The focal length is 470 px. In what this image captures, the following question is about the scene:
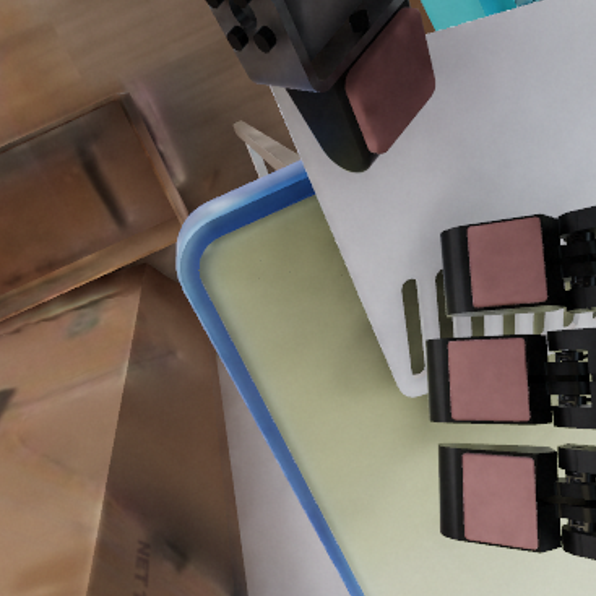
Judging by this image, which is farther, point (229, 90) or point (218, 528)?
point (229, 90)

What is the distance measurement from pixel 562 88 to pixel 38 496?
1.479 ft

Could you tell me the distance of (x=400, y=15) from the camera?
0.099m

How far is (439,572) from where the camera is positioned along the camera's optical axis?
239 millimetres

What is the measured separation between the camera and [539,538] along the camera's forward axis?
0.407 feet

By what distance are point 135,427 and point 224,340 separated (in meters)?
0.364

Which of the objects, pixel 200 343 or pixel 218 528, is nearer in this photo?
pixel 218 528

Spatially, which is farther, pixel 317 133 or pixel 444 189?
pixel 444 189

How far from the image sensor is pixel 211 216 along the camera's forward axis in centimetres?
14.1

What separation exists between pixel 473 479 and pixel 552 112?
0.111 metres

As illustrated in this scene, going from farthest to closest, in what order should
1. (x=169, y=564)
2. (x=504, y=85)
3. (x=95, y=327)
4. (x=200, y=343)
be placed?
(x=200, y=343) → (x=95, y=327) → (x=169, y=564) → (x=504, y=85)

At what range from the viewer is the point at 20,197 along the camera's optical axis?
2.600 ft

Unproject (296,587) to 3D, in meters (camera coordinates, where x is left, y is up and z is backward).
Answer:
(0.002, -0.318, -0.496)

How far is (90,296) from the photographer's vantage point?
0.799m

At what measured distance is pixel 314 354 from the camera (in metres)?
0.168

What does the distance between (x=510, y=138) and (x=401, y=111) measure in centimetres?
6.0

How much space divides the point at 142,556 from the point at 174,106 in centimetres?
69.2

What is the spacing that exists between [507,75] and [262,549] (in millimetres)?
558

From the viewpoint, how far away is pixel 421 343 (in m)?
0.177

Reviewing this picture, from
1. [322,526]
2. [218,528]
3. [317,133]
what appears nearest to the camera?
[317,133]

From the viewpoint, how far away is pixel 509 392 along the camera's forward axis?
0.136 meters

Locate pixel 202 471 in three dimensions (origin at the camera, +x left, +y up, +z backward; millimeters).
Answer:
(102, -185, -483)

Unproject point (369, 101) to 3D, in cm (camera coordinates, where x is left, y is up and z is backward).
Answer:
(-1.4, 3.9, -10.0)
